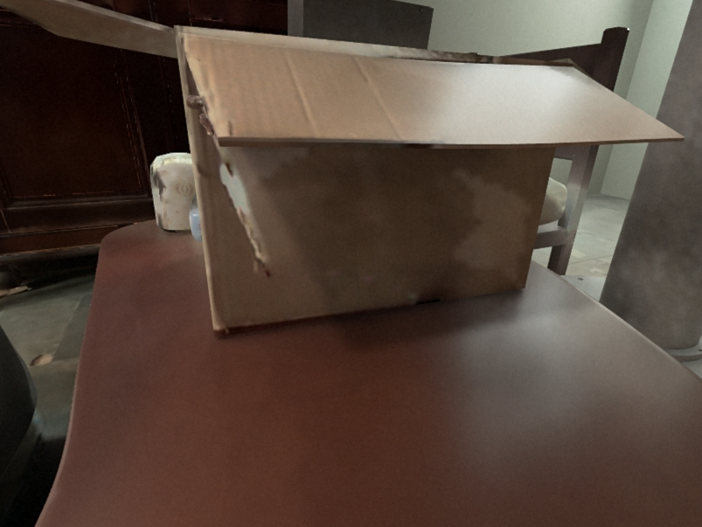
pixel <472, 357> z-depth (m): 0.416
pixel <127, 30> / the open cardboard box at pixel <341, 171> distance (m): 0.238
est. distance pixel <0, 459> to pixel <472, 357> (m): 0.719
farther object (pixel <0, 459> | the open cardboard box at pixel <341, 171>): pixel <0, 459>
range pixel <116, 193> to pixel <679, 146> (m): 1.626
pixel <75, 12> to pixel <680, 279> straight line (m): 0.804
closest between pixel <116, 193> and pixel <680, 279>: pixel <680, 279>
